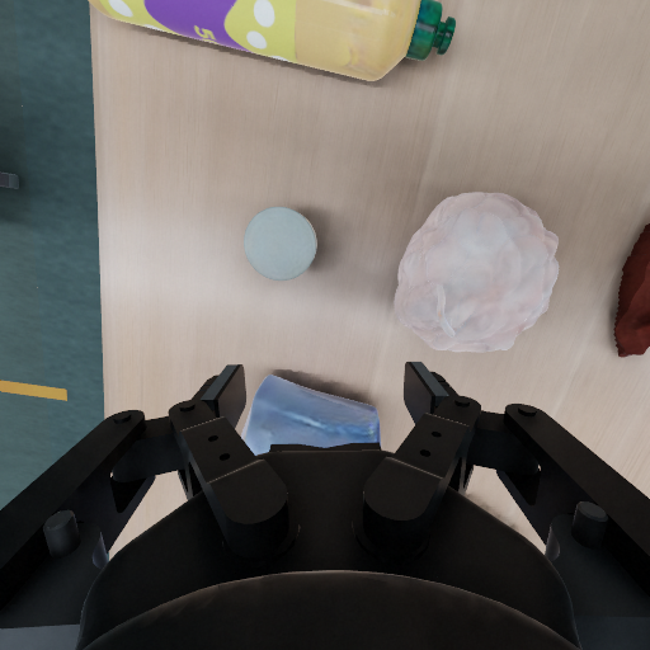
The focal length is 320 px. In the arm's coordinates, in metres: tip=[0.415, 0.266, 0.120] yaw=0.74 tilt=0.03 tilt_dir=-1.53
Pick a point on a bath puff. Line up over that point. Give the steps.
Bath puff: pixel (470, 243)
Spot straight below the gripper: (327, 309)
Error right in the picture ≈ 0.096 m
Error up in the picture ≈ 0.062 m
Picture right, in the arm's axes = (cos(yaw), sin(yaw)) = (cos(0.74), sin(0.74)) = (0.738, 0.674)
Picture up, in the arm's axes = (-sin(yaw), cos(yaw)) = (-0.674, 0.738)
Move = error right × picture right + error up × picture up = 0.096 × (0.738, 0.674) + 0.062 × (-0.674, 0.738) = (0.029, 0.110) m
New position = tip + move = (0.415, 0.266) + (0.029, 0.110) = (0.444, 0.376) m
Length of the move = √(0.029² + 0.110²) = 0.114 m
Lined up before the move (within 0.02 m)? 0.114 ≥ 0.02, so no
